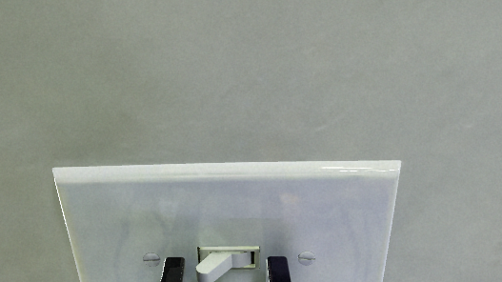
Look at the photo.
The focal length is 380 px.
What's the left-right and up-down distance between where the gripper is pointing and pixel 151,254?
[1] right: 2.9 centimetres, up: 0.7 centimetres [2] left: 2.9 centimetres, up: 0.7 centimetres
2

How far are you from pixel 146,261? Measure from the fingertips.
[1] 6.0 centimetres [2] 1.8 centimetres [3] 11.1 centimetres [4] 3.3 centimetres
4

how far ahead of the gripper tips is pixel 151,254 along its axis
0.5 centimetres

